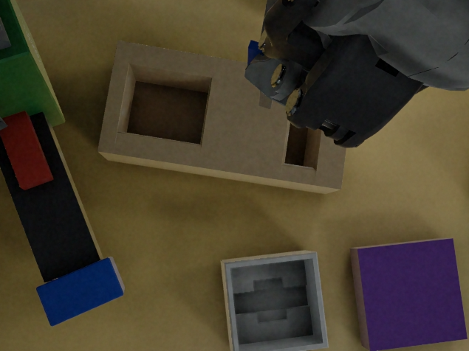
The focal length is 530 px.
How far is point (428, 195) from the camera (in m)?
0.374
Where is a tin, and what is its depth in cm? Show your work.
Pixel: (271, 312)
Edge pixels: (226, 309), (322, 298)
Size in pixels = √((322 − 226)² + (309 − 298)²) = 97 px
True size ≈ 5.9 cm
Distance from the camera = focal length × true size ÷ size in pixels = 530 × 5.9 ÷ 97 = 32.2 cm
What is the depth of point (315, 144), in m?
0.332
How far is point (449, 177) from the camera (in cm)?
37.7
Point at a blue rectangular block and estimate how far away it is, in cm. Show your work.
Pixel: (100, 279)
Edge pixels: (42, 307), (119, 273)
Size in pixels = √((119 − 42)² + (307 − 273)²) = 84 px
True size ≈ 4.2 cm
Distance from the camera = focal length × true size ÷ size in pixels = 530 × 4.2 ÷ 84 = 26.5 cm
